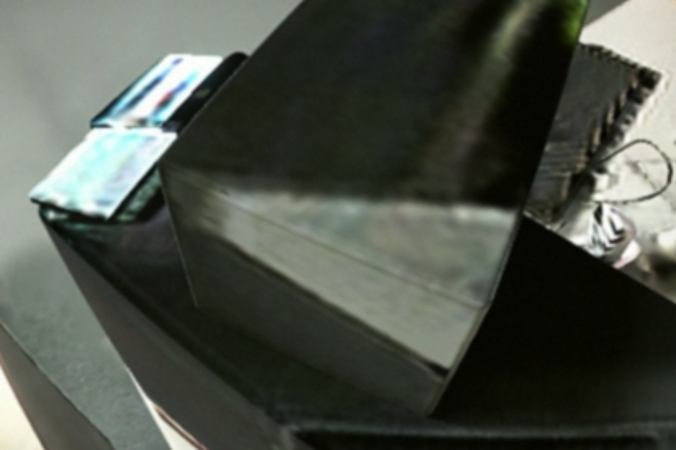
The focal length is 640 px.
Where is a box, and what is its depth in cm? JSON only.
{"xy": [406, 74], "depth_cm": 26.5}
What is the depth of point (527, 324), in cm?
32.8
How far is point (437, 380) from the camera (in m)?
0.252
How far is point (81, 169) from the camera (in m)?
0.357
